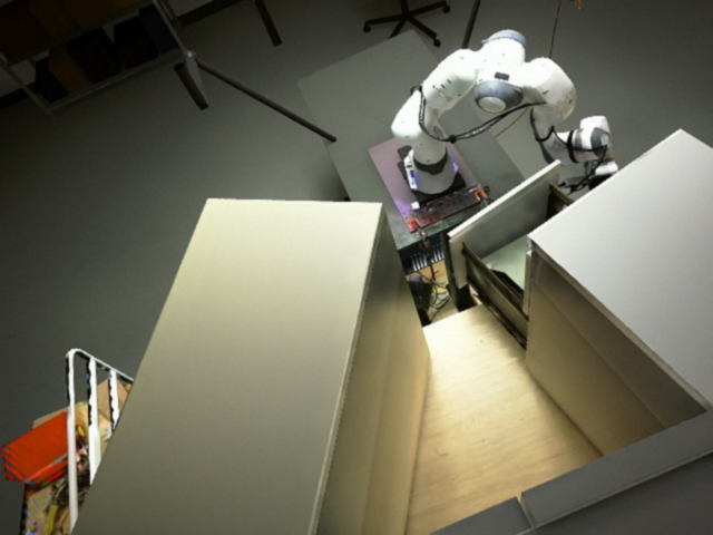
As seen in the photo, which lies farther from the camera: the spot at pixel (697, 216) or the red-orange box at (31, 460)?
The red-orange box at (31, 460)
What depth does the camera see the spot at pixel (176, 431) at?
Around 86.8 cm
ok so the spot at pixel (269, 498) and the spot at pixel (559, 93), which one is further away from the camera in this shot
The spot at pixel (559, 93)
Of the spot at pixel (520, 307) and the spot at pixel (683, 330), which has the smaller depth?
The spot at pixel (683, 330)
